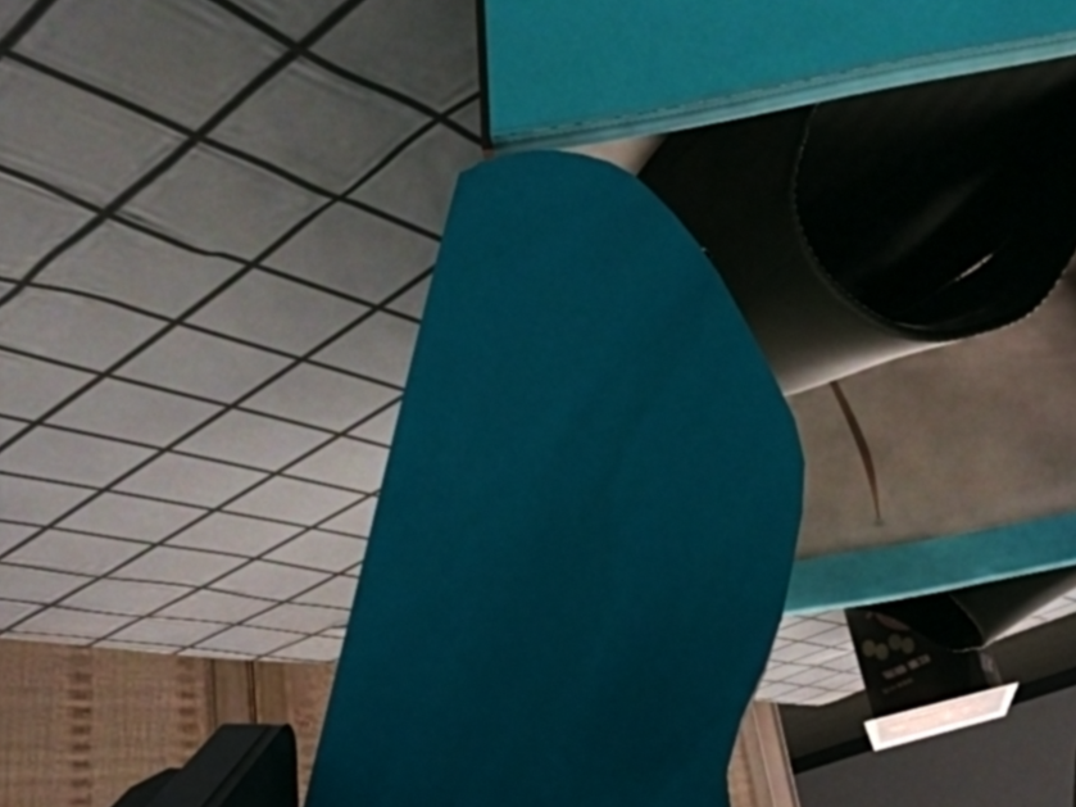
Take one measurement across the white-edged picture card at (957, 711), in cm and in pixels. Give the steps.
Real size ≈ 9.0 cm
Edges: (869, 736), (1011, 697)
Size in pixels = √((1011 − 869)² + (736 − 697)²) = 147 px
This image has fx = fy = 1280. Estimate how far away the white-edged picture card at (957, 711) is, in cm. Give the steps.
Depth = focal length × real size ÷ size in pixels = 1280 × 9.0 ÷ 147 = 78.4 cm
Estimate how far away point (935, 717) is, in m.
0.794
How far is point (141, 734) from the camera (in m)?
0.757
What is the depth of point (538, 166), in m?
0.161
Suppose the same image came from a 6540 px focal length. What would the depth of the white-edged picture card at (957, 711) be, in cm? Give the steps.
Depth = focal length × real size ÷ size in pixels = 6540 × 9.0 ÷ 147 = 400.4 cm
